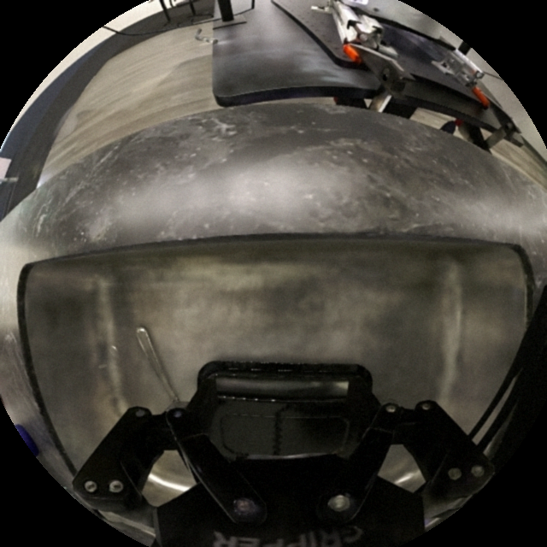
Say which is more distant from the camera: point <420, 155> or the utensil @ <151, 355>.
The utensil @ <151, 355>.

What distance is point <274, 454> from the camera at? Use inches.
About 6.8 in.

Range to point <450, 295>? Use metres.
About 0.211 m.

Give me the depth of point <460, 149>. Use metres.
About 0.089 m.

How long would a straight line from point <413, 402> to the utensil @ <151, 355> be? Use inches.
About 14.6 in.

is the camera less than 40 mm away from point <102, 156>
Nope.

